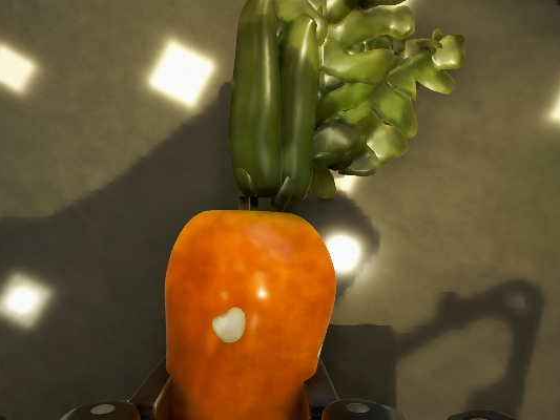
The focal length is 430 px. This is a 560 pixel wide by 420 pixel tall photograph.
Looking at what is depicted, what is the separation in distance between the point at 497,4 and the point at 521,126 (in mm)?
44

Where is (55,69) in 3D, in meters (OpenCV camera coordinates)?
(-0.078, -0.049, 0.145)

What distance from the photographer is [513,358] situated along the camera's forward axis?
142 mm

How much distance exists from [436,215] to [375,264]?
0.086ft

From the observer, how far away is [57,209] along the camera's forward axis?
5.57 inches

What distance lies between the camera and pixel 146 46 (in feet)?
0.481

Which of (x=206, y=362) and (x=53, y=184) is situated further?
(x=53, y=184)

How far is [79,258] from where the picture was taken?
0.461ft

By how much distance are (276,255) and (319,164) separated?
0.090 feet

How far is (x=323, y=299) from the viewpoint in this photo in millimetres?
93

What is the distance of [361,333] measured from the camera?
0.141 m

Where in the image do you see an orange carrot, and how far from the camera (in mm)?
(223, 331), 86 mm

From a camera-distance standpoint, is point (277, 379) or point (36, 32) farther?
point (36, 32)

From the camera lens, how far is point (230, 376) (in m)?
0.087

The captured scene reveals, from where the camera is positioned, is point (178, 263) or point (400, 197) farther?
point (400, 197)

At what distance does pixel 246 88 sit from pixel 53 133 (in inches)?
3.40

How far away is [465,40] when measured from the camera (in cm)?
15.0

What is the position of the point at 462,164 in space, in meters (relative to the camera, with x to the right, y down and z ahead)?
(0.062, -0.015, 0.146)
